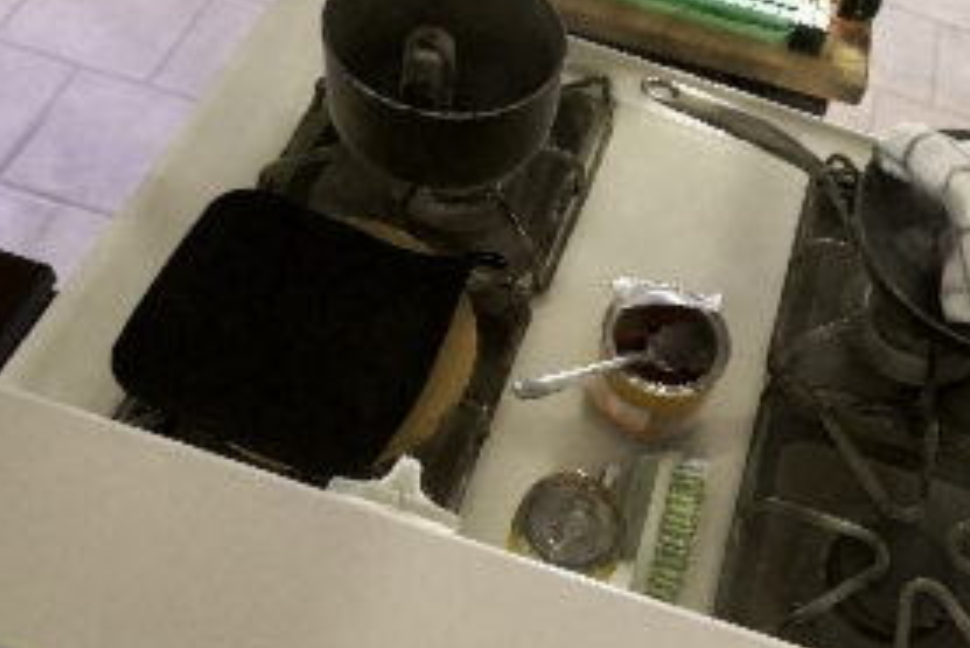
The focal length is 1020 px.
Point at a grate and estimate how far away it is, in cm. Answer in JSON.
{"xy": [926, 478], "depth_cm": 66.6}
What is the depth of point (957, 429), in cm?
76.1
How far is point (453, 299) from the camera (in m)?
0.65
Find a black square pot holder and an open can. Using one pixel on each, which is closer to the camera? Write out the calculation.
Black square pot holder: pixel (232, 306), depth ≈ 61.7 cm
Open can: pixel (653, 306), depth ≈ 69.3 cm
Depths: 61.7 < 69.3
Answer: black square pot holder
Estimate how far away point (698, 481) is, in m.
0.63
